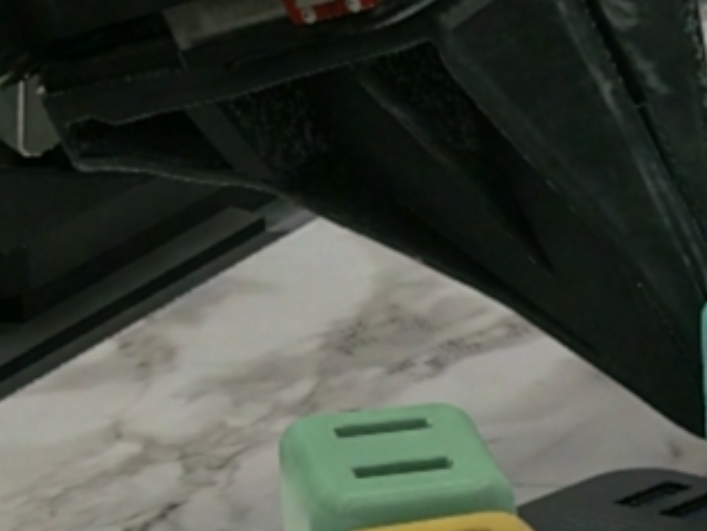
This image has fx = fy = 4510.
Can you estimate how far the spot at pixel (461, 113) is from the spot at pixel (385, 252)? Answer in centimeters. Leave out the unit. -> 31.9
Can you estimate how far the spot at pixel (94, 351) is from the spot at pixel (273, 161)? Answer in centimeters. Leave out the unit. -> 24.4
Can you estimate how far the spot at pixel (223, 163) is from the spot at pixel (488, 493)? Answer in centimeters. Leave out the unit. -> 13.7
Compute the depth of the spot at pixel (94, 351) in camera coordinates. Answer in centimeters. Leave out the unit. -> 92.6
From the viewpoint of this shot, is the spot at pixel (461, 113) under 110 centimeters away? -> Yes.
